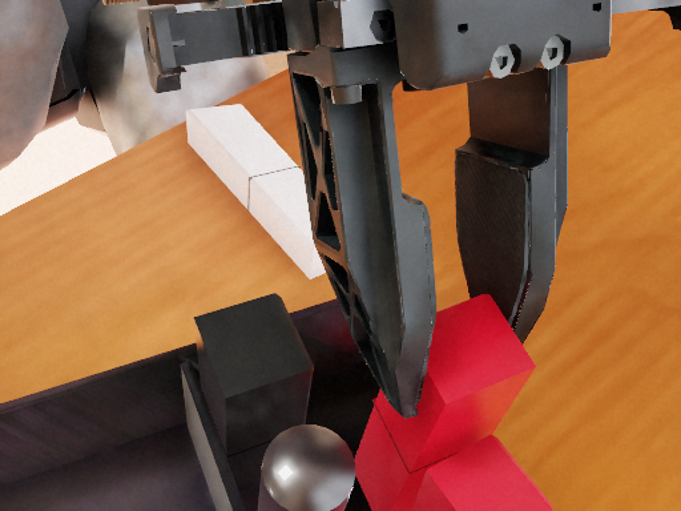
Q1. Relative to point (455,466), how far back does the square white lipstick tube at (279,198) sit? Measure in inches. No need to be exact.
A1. Approx. 4 in.

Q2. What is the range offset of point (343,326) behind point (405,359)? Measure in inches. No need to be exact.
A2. Approx. 4 in.

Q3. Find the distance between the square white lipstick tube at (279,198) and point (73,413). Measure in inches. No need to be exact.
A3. Approx. 4 in.

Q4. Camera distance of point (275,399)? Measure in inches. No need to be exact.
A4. Approx. 8 in.

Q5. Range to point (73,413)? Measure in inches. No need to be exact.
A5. Approx. 9 in.

